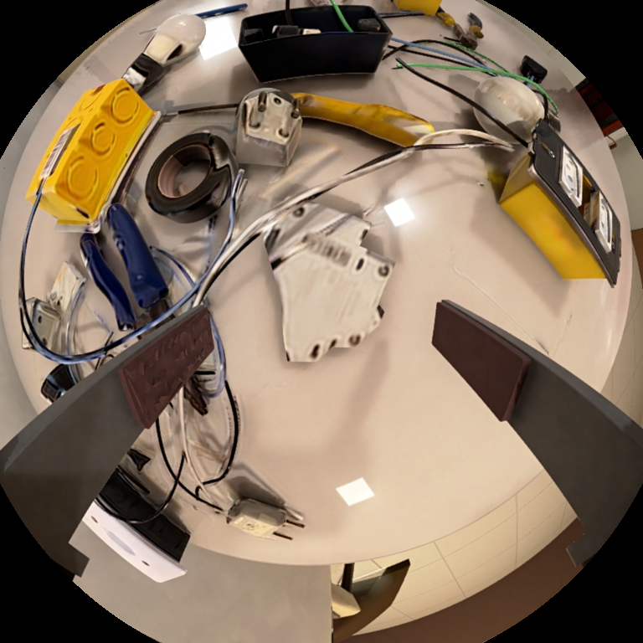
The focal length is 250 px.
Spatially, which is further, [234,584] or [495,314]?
[234,584]

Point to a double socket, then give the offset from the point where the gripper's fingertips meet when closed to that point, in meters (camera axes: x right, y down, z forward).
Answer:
(578, 246), offset (0.176, -0.053, 0.000)

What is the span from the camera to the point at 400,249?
0.141m

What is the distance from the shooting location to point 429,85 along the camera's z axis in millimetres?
130

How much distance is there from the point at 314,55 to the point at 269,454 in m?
0.288

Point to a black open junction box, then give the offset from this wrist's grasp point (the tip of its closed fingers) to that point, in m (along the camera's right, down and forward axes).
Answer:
(301, 54), offset (-0.015, -0.193, 0.003)

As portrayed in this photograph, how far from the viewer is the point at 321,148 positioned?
13.7cm

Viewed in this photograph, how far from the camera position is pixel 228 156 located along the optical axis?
4.68 inches

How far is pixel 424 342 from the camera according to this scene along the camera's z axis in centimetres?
14.4

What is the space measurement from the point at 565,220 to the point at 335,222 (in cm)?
15.2

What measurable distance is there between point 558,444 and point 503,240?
159mm

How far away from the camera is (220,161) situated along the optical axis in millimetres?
119

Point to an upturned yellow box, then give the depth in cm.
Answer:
(102,151), 9.6 cm

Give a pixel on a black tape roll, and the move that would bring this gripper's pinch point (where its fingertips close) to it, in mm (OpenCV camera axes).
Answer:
(213,198), offset (-65, -74, 26)

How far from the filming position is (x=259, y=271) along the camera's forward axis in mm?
142

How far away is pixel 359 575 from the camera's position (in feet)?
3.353

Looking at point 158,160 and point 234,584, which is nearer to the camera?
point 158,160

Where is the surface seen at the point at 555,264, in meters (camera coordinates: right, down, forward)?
(0.190, -0.046, 0.134)

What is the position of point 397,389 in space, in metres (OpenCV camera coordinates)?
(0.047, 0.043, 0.146)

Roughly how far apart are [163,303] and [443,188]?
0.196 meters

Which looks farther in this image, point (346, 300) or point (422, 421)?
point (422, 421)
